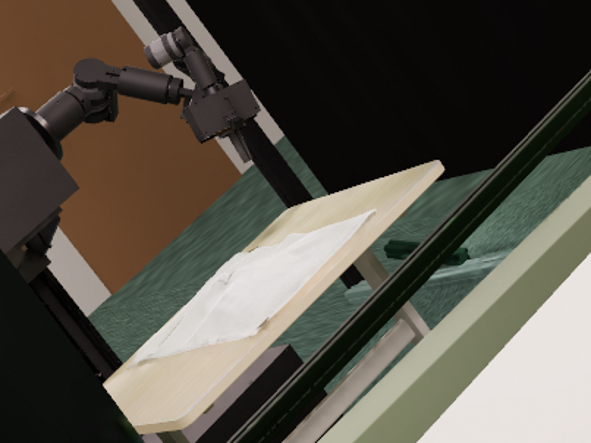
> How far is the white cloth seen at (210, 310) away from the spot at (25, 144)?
0.81 m
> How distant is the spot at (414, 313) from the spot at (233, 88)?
0.67 m
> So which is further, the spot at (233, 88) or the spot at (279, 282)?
The spot at (233, 88)
